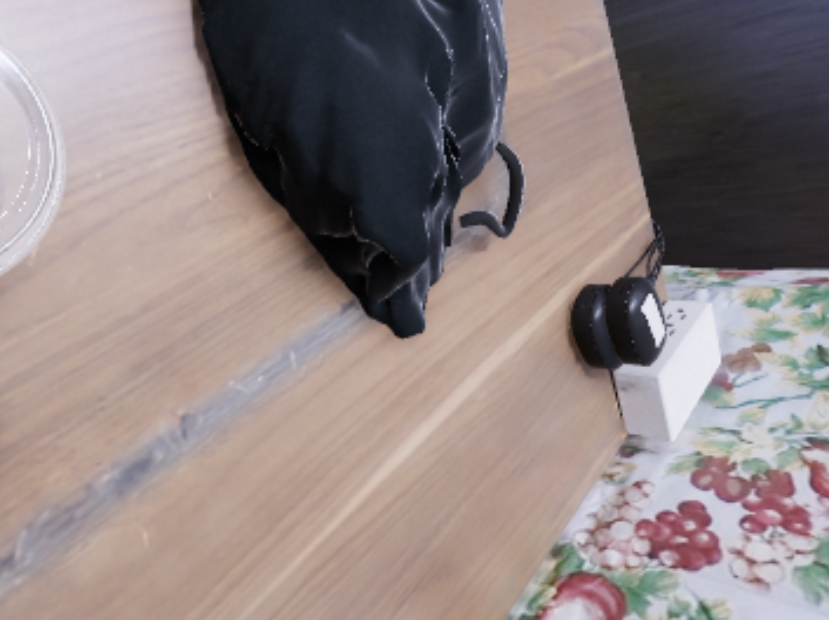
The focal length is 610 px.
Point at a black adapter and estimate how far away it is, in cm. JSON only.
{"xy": [632, 344], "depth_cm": 48.5}
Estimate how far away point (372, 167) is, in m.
0.28
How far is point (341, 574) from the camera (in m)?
0.34
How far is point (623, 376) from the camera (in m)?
0.55
